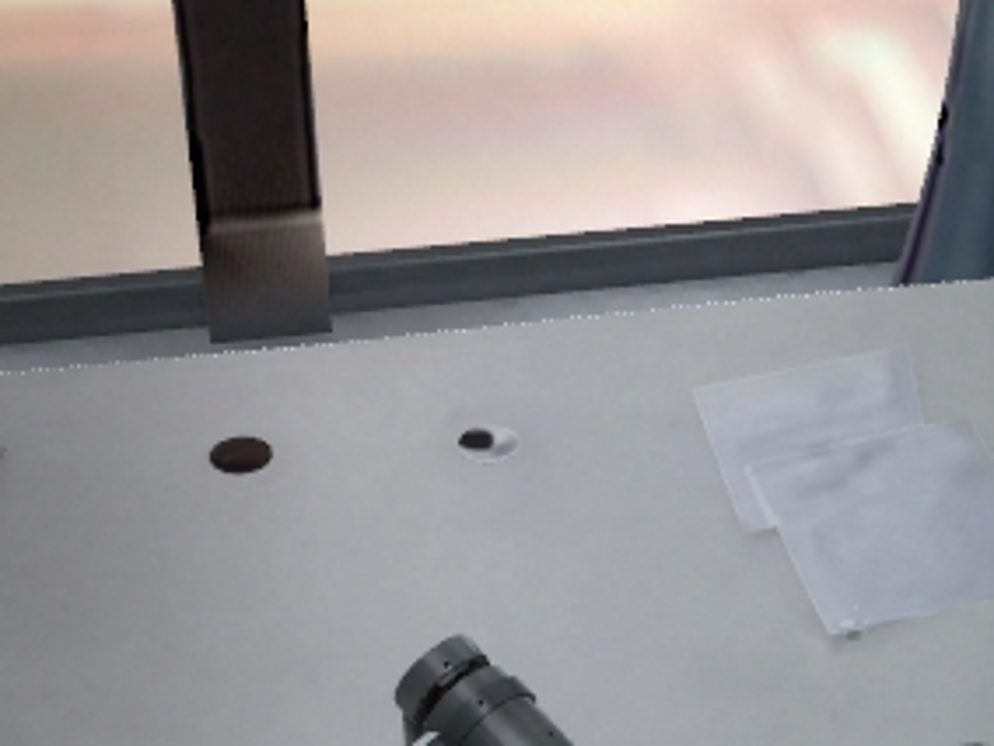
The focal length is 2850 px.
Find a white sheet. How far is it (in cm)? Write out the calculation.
Pixel: (845, 387)
Edges: (718, 460), (923, 419)
Size in the image = √((923 − 718)² + (460 − 419)²) = 209 px
True size ≈ 17.7 cm
Distance from the camera = focal length × true size / size in the image = 2850 × 17.7 / 209 = 241.4 cm
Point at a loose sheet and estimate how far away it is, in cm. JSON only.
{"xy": [908, 565], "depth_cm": 217.5}
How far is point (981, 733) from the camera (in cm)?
203.0
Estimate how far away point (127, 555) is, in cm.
215.1
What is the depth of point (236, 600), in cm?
211.5
